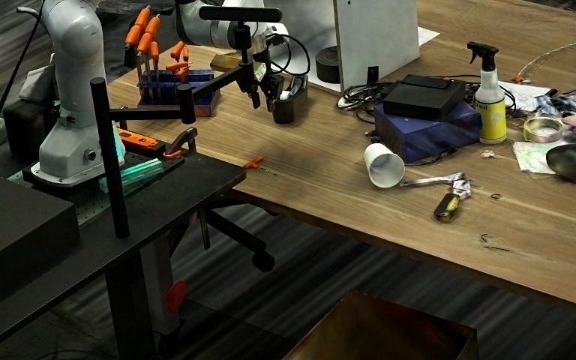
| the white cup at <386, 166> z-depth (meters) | 4.29 |
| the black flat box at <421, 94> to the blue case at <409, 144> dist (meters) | 0.15 |
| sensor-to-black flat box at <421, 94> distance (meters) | 4.36 |
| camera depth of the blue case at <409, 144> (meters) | 4.29 |
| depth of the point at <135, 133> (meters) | 4.27 |
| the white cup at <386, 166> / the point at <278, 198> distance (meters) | 0.27 |
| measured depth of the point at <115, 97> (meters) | 4.77 |
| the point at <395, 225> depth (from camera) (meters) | 4.07 |
